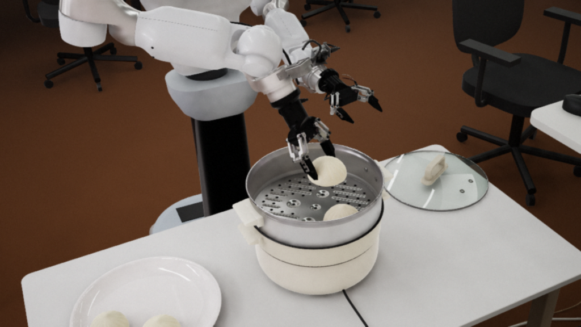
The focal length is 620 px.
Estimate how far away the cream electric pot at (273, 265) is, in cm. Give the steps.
Actual span ≈ 24.7 cm
Opposite edges: (263, 271), (375, 262)
Span in the image = √((375 − 263)² + (271 − 262)²) = 112 px
Distance = focal length × actual span ÷ span in the image = 620 × 24.7 ÷ 112 = 136.7 cm
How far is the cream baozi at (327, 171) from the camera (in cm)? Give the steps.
Actual span ≈ 6.5 cm
Opposite edges: (327, 156), (327, 186)
Span in the image = 186 − 156 = 30 px
Distance = focal length × actual span ÷ span in the image = 620 × 6.5 ÷ 30 = 134.3 cm
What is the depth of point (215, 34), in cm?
122.7
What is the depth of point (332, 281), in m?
1.314
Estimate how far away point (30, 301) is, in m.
1.376
